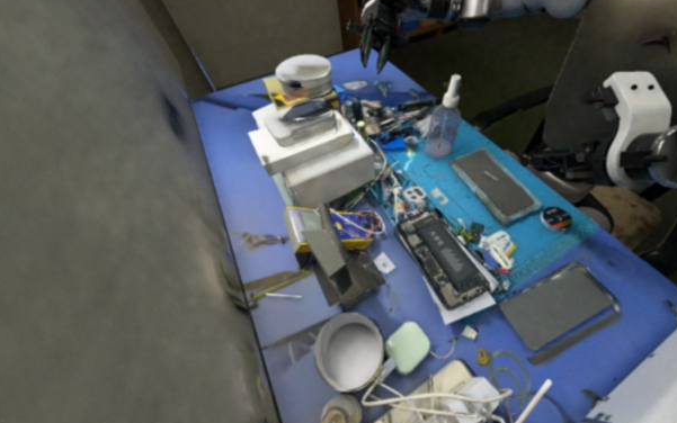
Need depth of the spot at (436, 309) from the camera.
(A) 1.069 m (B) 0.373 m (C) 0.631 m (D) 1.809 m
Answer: (B) 0.373 m
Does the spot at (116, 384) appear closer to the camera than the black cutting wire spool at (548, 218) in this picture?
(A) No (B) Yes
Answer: (B) Yes
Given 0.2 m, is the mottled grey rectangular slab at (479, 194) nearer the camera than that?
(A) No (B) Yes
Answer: (A) No
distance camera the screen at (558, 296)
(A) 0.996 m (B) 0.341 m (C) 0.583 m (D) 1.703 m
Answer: (B) 0.341 m
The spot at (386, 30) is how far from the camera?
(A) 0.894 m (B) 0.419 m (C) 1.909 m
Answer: (B) 0.419 m
